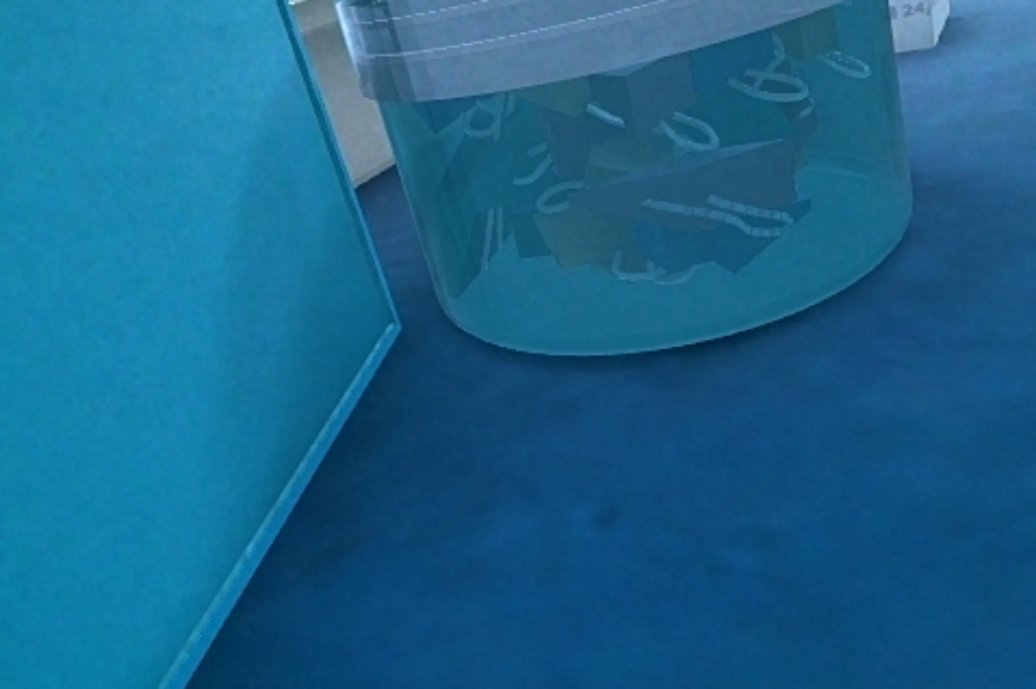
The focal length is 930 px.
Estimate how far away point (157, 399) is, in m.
0.113
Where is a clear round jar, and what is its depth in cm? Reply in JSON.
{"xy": [813, 137], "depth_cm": 14.2}
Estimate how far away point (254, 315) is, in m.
0.138
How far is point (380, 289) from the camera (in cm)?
18.4
